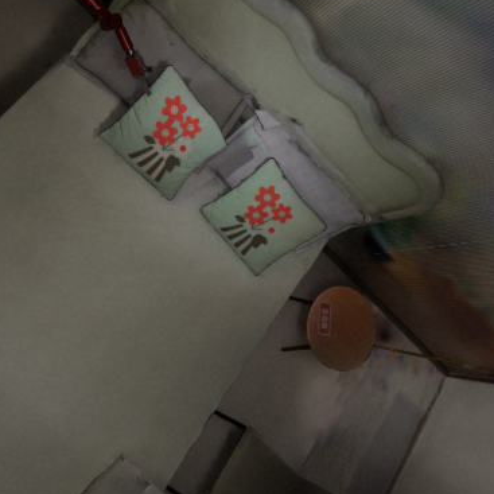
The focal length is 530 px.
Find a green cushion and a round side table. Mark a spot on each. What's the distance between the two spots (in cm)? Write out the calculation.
Green cushion: pixel (164, 132), depth ≈ 217.2 cm
Round side table: pixel (334, 321), depth ≈ 284.9 cm
Gap in the image plane ≈ 122.3 cm
Depth gap = 284.9 - 217.2 = 67.7 cm
Total distance = √(gap in the image plane² + depth gap²) = √(122.3² + 67.7²) = 139.8 cm
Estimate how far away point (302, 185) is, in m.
2.40
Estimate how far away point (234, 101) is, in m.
2.36
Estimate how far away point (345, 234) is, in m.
3.13
